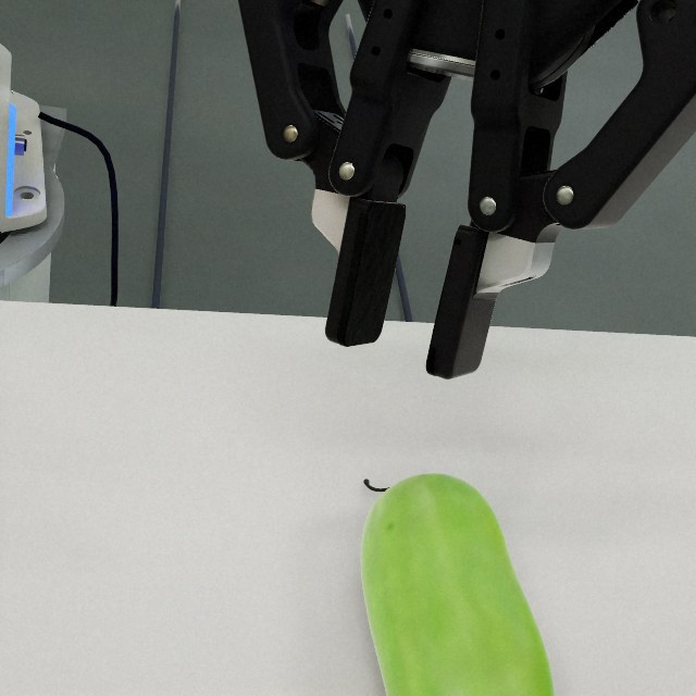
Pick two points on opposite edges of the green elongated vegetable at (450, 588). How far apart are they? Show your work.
True size ≈ 5.0 cm
Opposite edges: (365, 604), (517, 576)
Size in the image = √((517 - 365)² + (604 - 576)²) = 155 px
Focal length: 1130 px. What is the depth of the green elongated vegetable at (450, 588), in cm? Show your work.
Depth = focal length × true size / size in the image = 1130 × 5.0 / 155 = 36.5 cm
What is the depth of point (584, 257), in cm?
209.6
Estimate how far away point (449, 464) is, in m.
0.47
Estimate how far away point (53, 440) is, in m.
0.43
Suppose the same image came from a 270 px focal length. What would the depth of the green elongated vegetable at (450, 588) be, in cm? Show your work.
Depth = focal length × true size / size in the image = 270 × 5.0 / 155 = 8.7 cm
